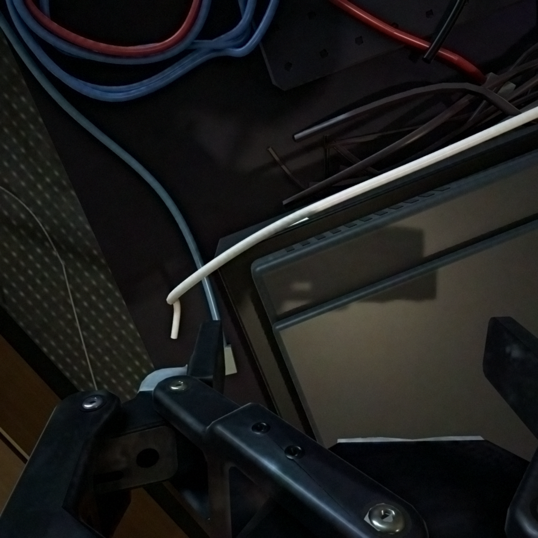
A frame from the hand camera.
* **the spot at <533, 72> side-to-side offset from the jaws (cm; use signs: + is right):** +16.6
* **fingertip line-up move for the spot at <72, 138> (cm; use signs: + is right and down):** (-16.3, -5.5)
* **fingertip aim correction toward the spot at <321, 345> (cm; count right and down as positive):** (-0.3, +2.9)
